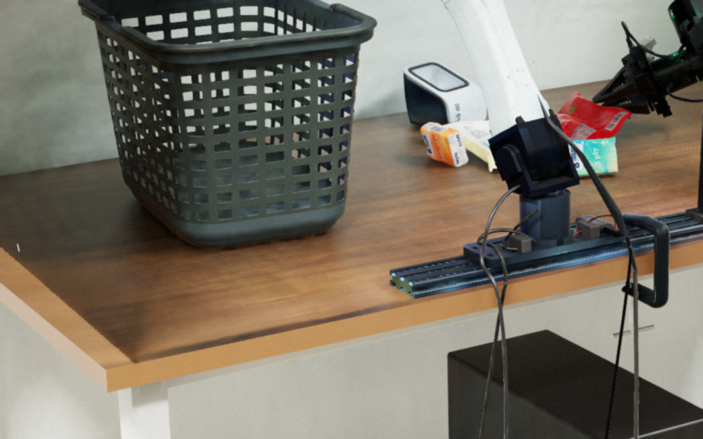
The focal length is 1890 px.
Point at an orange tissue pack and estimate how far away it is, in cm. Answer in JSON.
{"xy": [447, 140], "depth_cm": 272.4}
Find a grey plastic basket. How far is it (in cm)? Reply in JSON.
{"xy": [233, 198], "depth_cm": 236.0}
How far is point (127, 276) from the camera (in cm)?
231.5
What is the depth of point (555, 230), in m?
2.28
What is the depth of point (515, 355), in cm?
289.9
